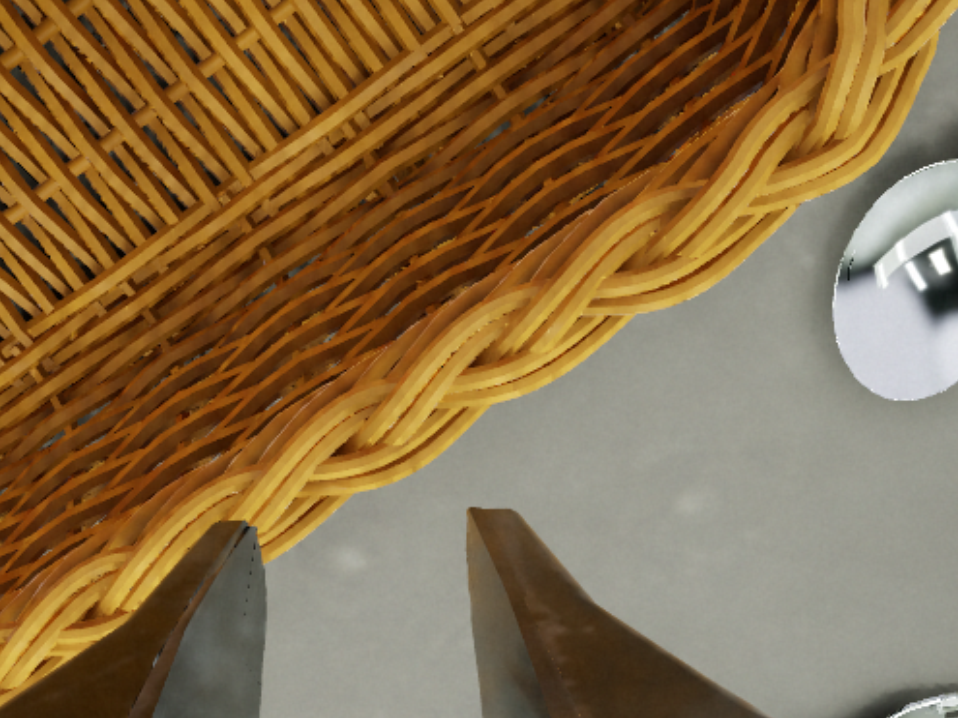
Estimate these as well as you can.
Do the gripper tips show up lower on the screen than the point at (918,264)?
Yes.
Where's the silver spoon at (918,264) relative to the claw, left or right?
Right.
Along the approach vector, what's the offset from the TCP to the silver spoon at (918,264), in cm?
8.2cm.
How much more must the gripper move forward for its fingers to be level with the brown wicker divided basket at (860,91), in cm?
4.5cm.
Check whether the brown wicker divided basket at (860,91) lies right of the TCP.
Yes.
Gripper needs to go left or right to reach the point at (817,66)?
Right.
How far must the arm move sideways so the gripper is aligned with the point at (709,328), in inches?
Right by 2.5in.
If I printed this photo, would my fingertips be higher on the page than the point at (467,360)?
No.
